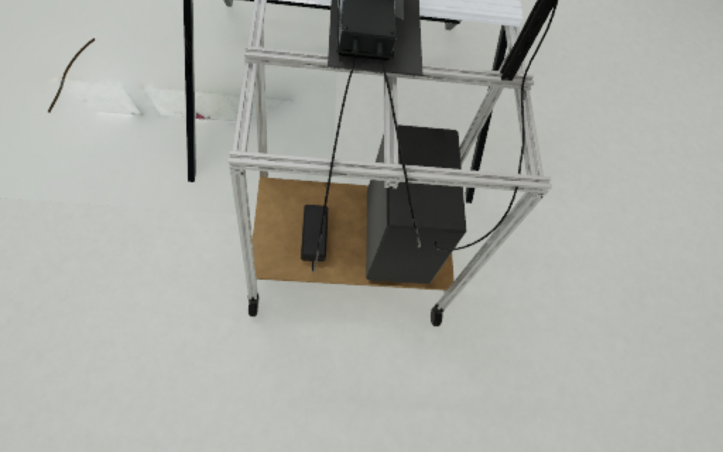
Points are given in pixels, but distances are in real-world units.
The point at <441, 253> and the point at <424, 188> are fifteen centimetres apart.
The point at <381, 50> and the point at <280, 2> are one hundred six centimetres apart.
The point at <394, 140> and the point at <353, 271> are fifty-two centimetres apart.
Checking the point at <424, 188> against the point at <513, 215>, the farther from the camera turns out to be the point at <424, 188>.
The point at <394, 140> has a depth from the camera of ninety centimetres.
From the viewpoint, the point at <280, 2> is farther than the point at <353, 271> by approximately forty-four centimetres.
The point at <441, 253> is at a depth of one hundred nineteen centimetres.
